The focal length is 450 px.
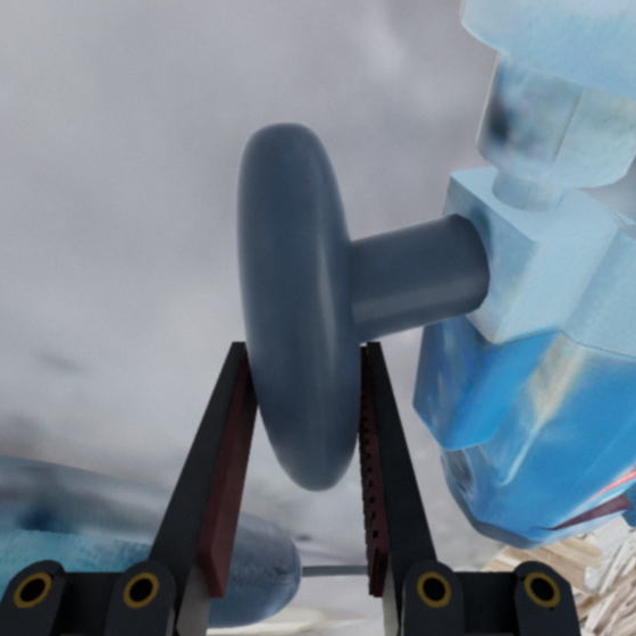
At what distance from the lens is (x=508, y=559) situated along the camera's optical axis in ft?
5.524

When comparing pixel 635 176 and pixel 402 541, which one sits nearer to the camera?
pixel 402 541

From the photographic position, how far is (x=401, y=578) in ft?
0.279

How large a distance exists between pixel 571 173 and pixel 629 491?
0.638 ft

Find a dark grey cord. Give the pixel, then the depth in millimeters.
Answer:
(360, 569), 329 millimeters

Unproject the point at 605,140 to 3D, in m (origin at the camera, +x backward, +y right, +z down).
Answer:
(-0.091, 0.059, -0.037)

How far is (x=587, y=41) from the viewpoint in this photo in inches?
3.04

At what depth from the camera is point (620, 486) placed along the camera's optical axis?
19.9cm

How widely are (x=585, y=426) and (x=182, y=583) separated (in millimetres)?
133

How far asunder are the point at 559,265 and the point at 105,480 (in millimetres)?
239

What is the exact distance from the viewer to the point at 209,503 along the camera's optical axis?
0.329 feet

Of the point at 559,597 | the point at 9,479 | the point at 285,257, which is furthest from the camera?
the point at 9,479

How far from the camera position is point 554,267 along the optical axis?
0.362 ft

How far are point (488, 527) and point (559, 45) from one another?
0.218 meters

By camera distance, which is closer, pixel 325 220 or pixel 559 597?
pixel 559 597

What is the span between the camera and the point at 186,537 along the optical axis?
0.305ft

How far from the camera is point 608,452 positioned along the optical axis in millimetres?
153

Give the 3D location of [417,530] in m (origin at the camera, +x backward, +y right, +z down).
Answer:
(-0.093, 0.021, 0.045)
